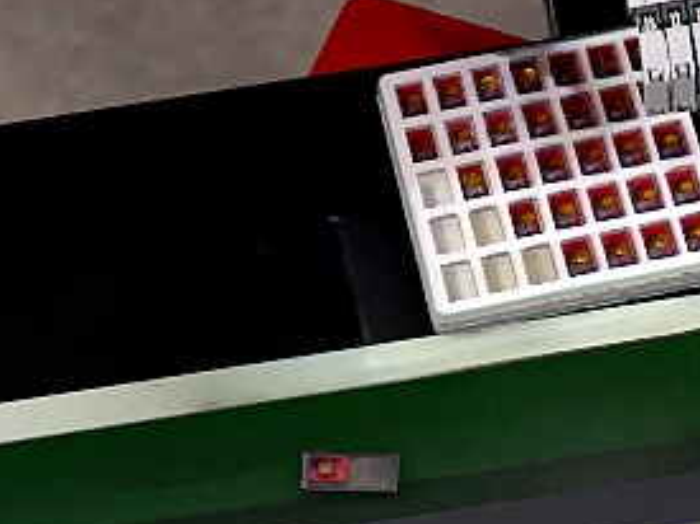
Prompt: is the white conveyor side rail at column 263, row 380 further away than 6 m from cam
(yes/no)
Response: no

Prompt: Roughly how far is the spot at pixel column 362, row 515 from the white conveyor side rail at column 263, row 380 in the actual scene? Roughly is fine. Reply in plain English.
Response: They're about 0.2 m apart.

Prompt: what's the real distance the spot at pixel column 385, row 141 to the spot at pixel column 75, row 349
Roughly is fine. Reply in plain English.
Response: About 0.5 m, straight-line.

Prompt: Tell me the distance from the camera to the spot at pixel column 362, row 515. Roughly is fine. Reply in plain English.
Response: It's about 3.4 m away.

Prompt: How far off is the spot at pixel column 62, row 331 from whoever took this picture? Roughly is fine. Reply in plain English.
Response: Roughly 3.5 m from the viewpoint.

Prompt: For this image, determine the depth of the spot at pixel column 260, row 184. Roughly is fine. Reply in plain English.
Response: It's roughly 3.6 m from the lens.

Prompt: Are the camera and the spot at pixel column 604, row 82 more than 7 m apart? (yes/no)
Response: no

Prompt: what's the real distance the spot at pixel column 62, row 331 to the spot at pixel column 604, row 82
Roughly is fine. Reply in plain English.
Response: Estimated: 0.7 m.

